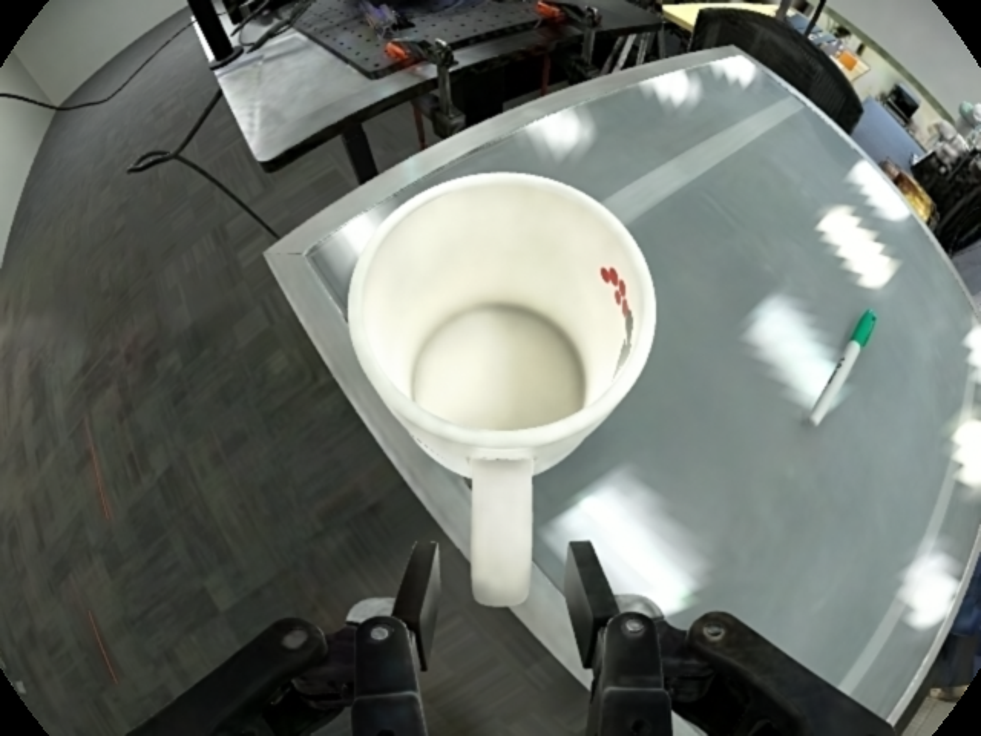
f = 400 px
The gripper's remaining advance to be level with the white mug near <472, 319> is 10.5 cm.
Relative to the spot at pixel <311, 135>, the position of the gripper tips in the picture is lower.
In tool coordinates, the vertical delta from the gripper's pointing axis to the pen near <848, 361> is 5.6 cm up.
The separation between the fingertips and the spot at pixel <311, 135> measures 37.0 cm.
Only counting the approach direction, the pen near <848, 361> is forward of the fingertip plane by 9.0 cm.
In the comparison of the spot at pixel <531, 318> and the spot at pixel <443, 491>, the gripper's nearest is the spot at pixel <443, 491>.
